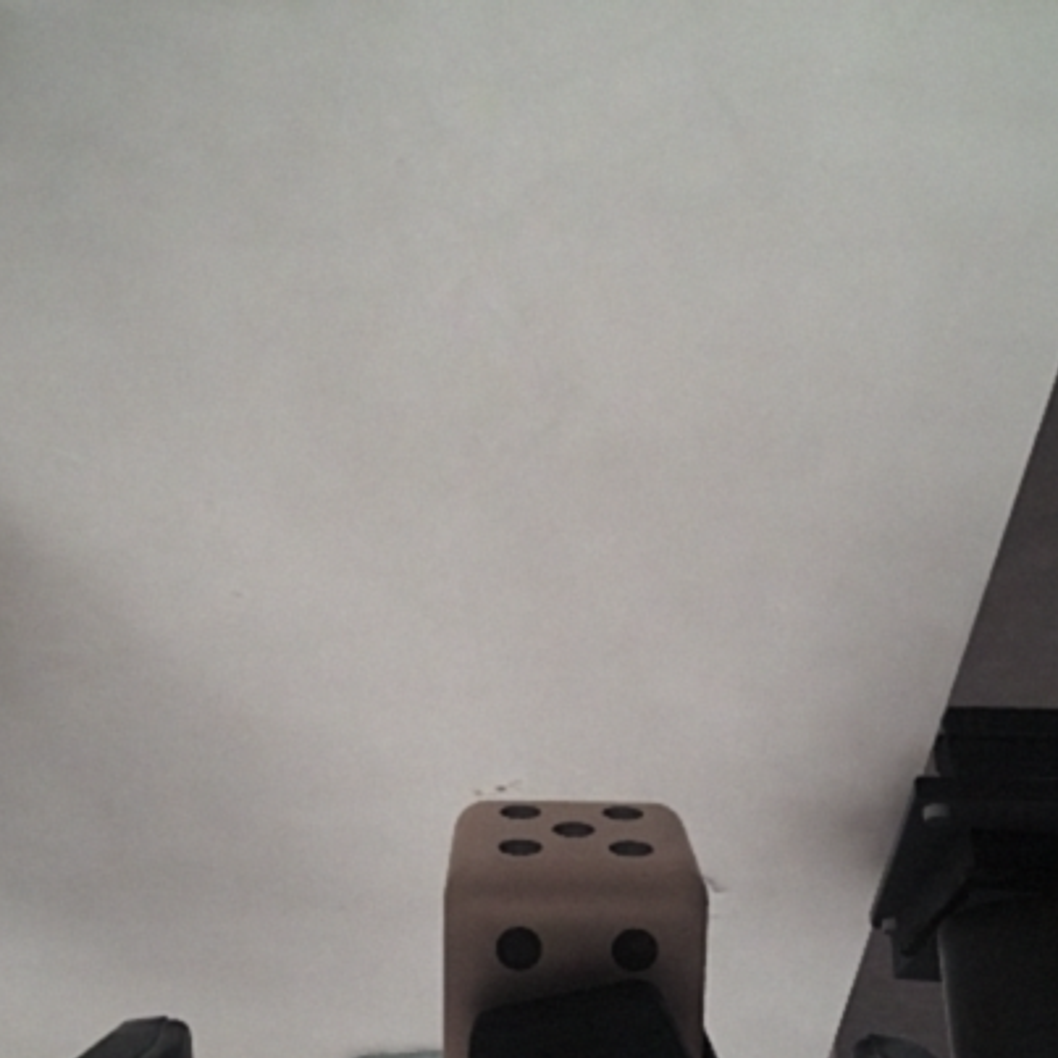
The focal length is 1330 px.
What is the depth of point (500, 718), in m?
0.429
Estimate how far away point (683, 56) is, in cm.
22.3
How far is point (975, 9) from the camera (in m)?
0.212
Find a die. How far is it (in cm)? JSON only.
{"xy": [529, 865], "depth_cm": 14.9}
